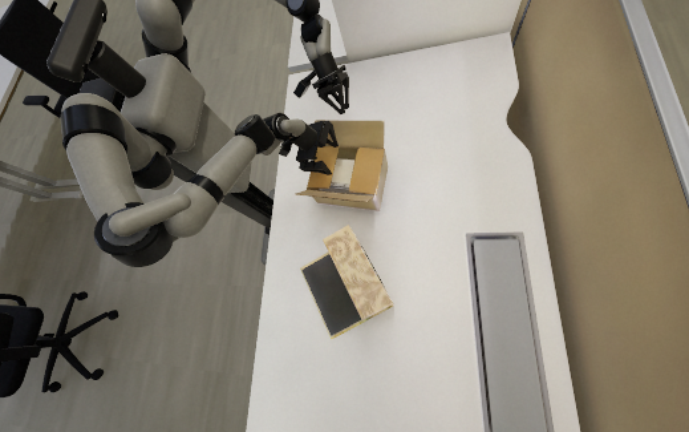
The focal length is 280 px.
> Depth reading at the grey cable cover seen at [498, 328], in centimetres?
69.4
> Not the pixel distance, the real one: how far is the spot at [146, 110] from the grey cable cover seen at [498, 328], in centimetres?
94.7
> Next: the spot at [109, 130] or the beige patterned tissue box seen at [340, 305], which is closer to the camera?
spot at [109, 130]
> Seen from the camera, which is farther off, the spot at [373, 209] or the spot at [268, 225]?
spot at [268, 225]
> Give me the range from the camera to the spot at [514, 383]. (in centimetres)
65.2
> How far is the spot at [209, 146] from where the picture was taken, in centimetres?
75.8
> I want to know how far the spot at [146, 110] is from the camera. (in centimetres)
56.7
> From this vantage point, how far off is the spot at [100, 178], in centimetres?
41.6
